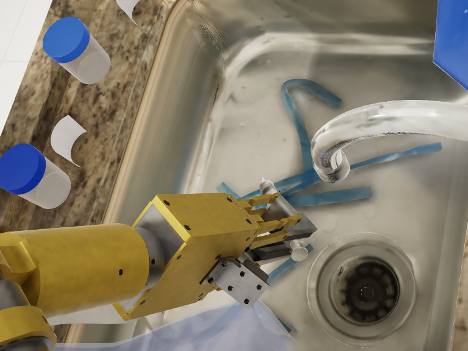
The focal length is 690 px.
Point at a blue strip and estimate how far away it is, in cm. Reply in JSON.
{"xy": [362, 192], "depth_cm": 71.3}
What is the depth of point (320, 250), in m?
0.716
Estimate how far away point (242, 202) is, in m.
0.539
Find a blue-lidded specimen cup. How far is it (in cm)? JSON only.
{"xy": [60, 184], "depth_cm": 63.1}
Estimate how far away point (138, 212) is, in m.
0.709
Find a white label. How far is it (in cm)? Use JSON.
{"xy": [63, 140], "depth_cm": 65.6}
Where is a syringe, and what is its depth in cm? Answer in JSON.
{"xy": [295, 252], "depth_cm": 62.7}
